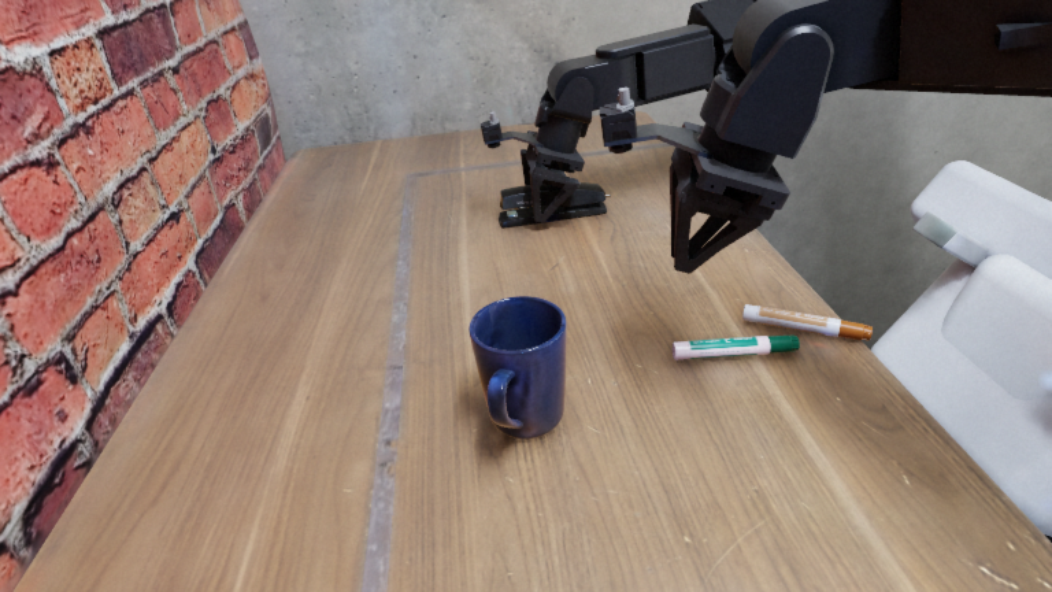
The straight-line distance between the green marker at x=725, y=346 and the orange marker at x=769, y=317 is 7.4 cm.
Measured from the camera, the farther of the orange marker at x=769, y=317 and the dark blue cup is the orange marker.
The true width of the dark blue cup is 7.4 cm.
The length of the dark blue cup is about 12.3 cm.
